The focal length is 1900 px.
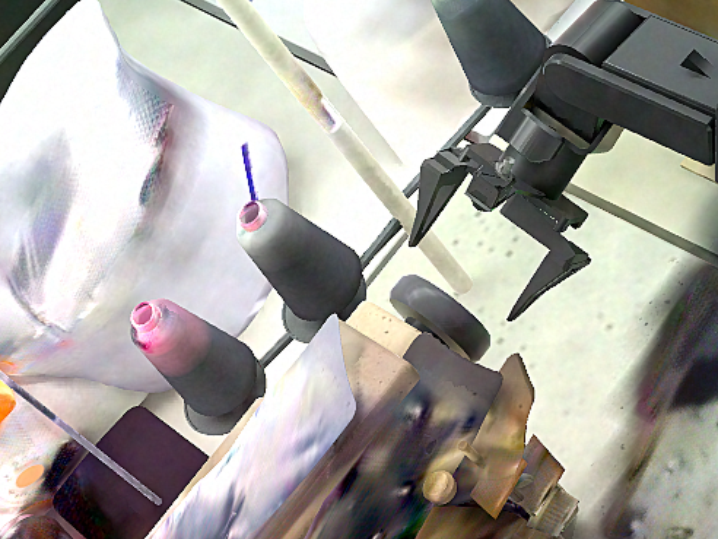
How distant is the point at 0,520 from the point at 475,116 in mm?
648

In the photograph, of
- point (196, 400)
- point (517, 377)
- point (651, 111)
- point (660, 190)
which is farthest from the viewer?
point (660, 190)

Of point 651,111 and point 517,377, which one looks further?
point 517,377

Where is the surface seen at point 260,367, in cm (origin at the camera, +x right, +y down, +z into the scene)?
(-9.4, 9.4, 181.5)

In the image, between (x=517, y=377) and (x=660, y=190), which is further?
(x=660, y=190)

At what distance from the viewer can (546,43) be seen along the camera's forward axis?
183.2 centimetres

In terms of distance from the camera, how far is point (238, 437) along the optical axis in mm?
1458

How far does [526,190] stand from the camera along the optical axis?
1458 millimetres

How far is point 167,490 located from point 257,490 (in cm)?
48.8

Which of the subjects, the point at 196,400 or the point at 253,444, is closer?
the point at 253,444

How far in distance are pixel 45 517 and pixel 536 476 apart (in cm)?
64.8

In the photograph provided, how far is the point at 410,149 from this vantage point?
2.044 metres

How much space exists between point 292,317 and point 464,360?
1.279ft

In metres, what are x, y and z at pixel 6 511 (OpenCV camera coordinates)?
(-0.365, 0.251, 1.956)

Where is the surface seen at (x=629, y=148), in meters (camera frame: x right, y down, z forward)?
(0.276, -0.124, 1.942)

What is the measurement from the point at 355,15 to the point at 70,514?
1.924 ft

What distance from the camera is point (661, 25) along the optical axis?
140.0 centimetres

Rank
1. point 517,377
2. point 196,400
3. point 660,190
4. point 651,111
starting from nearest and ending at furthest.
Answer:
point 651,111 < point 517,377 < point 196,400 < point 660,190

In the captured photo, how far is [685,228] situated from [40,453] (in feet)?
2.267

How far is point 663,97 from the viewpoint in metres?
1.362

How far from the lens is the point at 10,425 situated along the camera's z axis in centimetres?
190.6

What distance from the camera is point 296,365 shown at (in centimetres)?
146.7

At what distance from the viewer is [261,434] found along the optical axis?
144.9 centimetres
